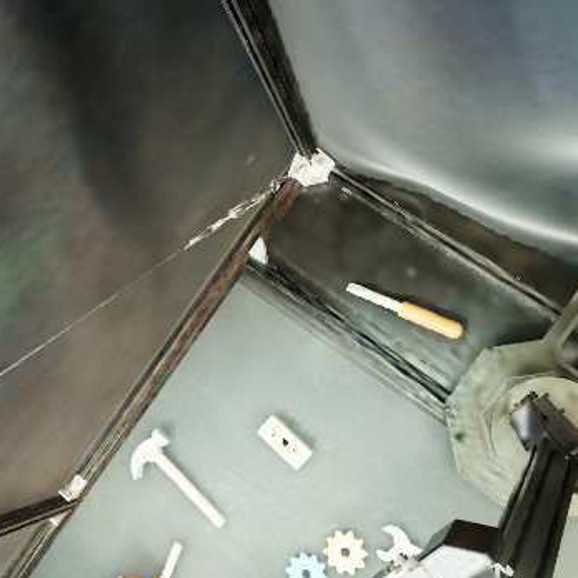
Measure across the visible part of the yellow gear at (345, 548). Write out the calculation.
Actual span ≈ 5.2 cm
Endpoints: (342, 572), (348, 531)
Apparent span = √((348 - 342)² + (572 - 531)²) = 41 px
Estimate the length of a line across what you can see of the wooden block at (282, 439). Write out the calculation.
Actual span ≈ 7.0 cm
Endpoints: (265, 423), (304, 460)
Apparent span = √((304 - 265)² + (460 - 423)²) = 54 px
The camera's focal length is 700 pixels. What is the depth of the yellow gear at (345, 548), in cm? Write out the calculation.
Distance from the camera = focal length · actual span / apparent span = 700 · 5.2 / 41 = 88.8 cm
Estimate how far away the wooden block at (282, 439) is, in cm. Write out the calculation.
Distance from the camera = focal length · actual span / apparent span = 700 · 7.0 / 54 = 90.7 cm
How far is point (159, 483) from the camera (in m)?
0.999
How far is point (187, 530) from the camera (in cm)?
97.7
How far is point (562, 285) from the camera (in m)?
1.025
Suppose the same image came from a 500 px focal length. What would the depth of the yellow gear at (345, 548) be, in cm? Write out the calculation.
Distance from the camera = focal length · actual span / apparent span = 500 · 5.2 / 41 = 63.4 cm
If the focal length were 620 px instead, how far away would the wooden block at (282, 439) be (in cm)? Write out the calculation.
Distance from the camera = focal length · actual span / apparent span = 620 · 7.0 / 54 = 80.4 cm
